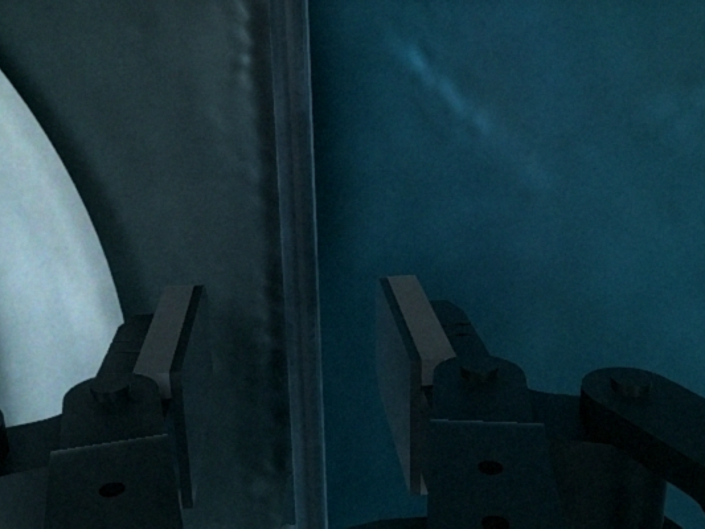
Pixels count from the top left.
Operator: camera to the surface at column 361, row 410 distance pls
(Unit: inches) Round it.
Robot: Close to 8 inches.
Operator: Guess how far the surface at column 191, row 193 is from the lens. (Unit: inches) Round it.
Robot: It's about 7 inches away.
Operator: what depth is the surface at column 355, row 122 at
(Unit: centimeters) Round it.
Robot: Approximately 17 centimeters.
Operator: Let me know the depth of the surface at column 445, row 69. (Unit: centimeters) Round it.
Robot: It's roughly 17 centimeters from the lens.
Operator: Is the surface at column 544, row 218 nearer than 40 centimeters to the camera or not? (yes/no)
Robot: yes
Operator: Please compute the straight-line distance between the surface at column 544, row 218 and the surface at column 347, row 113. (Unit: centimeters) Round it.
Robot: approx 4 centimeters
